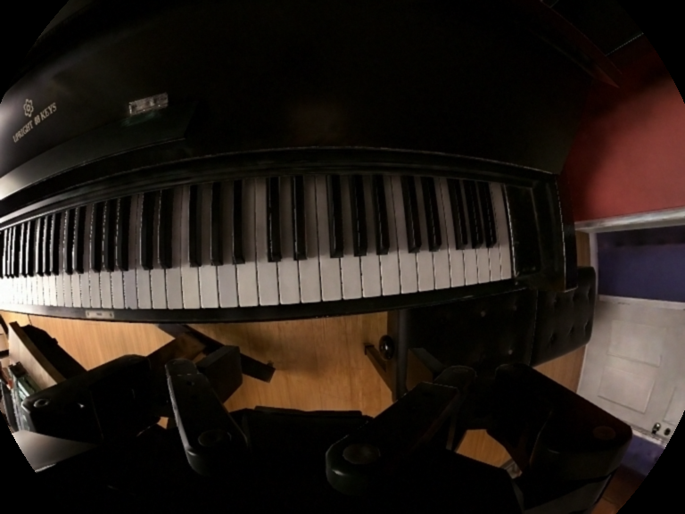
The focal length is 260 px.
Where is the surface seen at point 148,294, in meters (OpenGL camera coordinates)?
(-0.238, -0.045, -0.253)

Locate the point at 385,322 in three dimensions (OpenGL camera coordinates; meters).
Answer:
(0.187, -0.283, -1.081)

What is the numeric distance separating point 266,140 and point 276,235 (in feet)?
0.341

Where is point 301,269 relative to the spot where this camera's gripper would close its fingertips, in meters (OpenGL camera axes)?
(-0.035, 0.043, -0.152)

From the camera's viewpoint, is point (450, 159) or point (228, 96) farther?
point (450, 159)

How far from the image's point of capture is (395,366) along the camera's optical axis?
2.002 feet

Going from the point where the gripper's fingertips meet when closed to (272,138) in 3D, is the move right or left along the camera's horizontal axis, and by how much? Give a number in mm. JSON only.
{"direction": "left", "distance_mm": 52}

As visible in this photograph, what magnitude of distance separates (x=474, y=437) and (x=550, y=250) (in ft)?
4.904

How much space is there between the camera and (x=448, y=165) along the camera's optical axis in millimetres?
282

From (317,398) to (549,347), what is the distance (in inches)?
38.10

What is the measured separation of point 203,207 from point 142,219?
0.278 ft

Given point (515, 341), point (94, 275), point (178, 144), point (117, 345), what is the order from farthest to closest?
point (117, 345), point (515, 341), point (94, 275), point (178, 144)

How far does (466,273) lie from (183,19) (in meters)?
0.414

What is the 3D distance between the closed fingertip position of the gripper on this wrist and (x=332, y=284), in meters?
0.159

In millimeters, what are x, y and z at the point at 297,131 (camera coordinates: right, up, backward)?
(-40, 110, -207)

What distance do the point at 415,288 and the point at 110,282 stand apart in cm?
40.0

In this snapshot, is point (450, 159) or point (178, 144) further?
point (450, 159)

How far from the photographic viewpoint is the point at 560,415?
3.6 centimetres

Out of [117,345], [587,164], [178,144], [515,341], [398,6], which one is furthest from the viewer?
[117,345]

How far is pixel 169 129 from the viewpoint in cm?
15.7

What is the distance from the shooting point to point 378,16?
14.3 cm

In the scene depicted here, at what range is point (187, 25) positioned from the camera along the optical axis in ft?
0.390

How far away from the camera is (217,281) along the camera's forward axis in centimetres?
27.0

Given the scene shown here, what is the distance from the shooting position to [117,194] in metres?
0.233

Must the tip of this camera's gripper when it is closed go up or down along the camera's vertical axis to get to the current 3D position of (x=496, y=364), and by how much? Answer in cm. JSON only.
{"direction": "down", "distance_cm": 26.1}

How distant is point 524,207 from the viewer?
336mm
